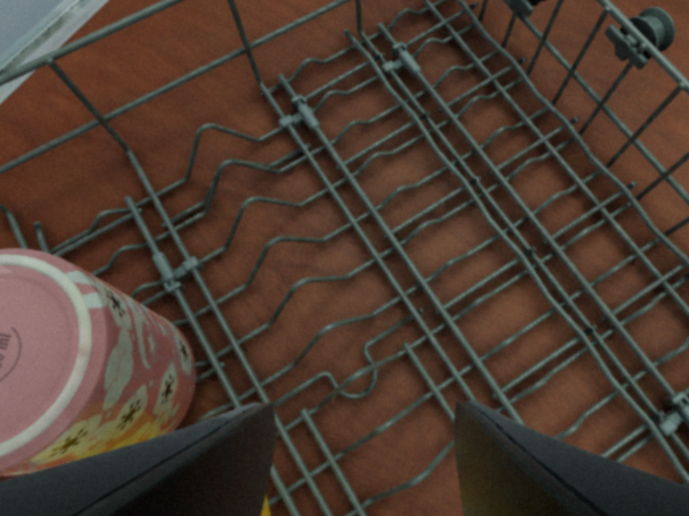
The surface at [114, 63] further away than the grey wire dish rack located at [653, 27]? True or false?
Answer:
True
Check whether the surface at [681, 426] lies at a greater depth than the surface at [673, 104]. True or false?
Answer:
False
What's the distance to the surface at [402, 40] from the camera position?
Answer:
38.1 centimeters.
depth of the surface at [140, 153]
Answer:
The depth is 36.3 centimeters.
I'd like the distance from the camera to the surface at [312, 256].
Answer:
It's about 33.3 centimeters away.
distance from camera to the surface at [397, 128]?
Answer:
I'd estimate 35.9 centimeters.
